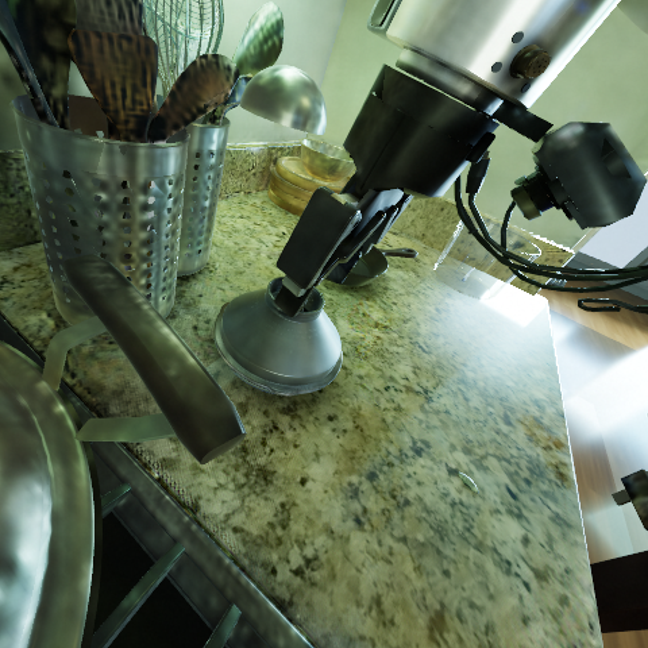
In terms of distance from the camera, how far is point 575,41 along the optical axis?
0.160 m

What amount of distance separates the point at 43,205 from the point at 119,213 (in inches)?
2.24

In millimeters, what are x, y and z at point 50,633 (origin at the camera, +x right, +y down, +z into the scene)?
(-85, 94, 81)

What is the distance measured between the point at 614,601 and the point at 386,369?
0.631 metres

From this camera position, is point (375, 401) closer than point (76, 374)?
No

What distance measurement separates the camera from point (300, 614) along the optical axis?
0.196m

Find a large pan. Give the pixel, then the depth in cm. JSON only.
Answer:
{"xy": [169, 366], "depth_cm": 12.4}

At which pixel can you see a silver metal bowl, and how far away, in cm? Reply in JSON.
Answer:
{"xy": [332, 165], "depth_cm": 61.6}

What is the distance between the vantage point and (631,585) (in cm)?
67.6

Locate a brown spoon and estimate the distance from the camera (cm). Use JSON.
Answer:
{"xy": [219, 77], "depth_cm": 24.4}

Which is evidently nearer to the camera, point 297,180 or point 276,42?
point 276,42

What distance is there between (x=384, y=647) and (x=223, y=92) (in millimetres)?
412

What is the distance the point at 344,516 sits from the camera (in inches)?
9.89

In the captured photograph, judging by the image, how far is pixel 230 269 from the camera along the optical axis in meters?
0.432

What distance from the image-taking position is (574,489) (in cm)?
37.7

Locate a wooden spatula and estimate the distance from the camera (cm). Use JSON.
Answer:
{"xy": [135, 58], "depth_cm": 19.5}

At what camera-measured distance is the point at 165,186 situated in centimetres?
21.4

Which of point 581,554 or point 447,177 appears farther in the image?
point 581,554

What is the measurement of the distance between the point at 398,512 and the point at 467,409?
0.561ft

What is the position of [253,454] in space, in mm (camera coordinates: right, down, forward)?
(-66, 104, 252)

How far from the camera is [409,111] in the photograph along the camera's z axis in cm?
17.3
